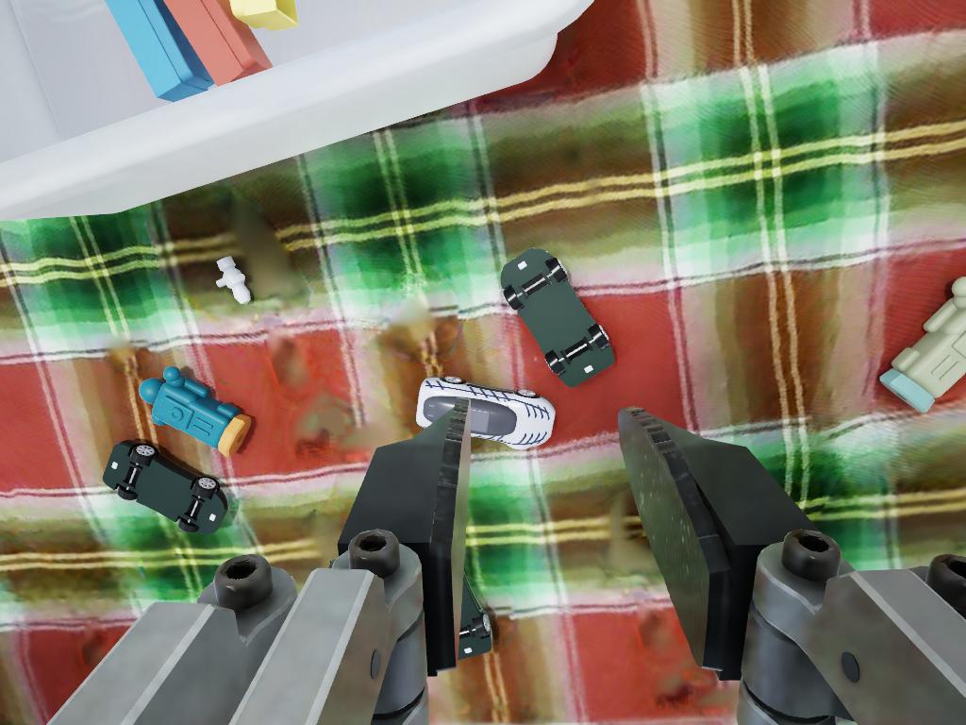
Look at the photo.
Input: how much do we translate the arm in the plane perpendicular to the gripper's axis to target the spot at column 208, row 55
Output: Aiming the tool tip at the spot at column 208, row 55 without moving forward requires 12.6 cm left and 9.2 cm up.
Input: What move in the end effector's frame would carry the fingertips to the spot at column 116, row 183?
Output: In the gripper frame, the offset from the fingertips to the spot at column 116, row 183 is 14.6 cm left, 4.5 cm up and 10.6 cm forward.
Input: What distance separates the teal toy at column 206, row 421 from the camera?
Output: Looking through the camera, the teal toy at column 206, row 421 is about 29.9 cm away.
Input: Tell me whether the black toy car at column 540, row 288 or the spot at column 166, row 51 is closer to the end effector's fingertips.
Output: Out of the black toy car at column 540, row 288 and the spot at column 166, row 51, the TCP is closer to the black toy car at column 540, row 288.
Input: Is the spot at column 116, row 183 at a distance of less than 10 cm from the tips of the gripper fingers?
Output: Nope
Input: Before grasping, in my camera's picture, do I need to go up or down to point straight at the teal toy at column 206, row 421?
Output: For the fingers to point right at the teal toy at column 206, row 421, the wrist-cam view says move down.
